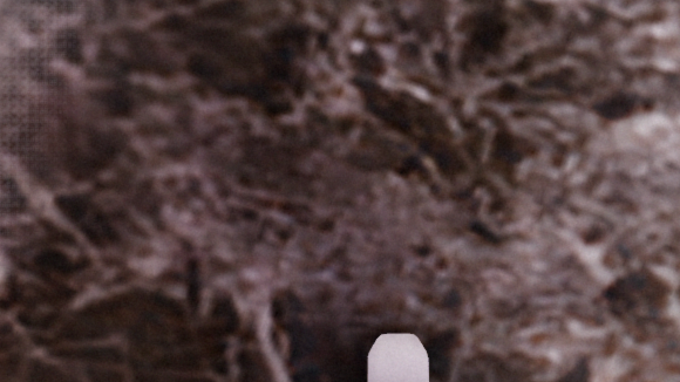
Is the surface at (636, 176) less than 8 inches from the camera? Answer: Yep.
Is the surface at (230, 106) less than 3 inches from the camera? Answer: Nope.
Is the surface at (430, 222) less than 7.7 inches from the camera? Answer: Yep.
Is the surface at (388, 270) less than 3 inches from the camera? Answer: Nope.
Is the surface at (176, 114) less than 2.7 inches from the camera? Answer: Nope.
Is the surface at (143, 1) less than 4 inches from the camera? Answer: Nope.
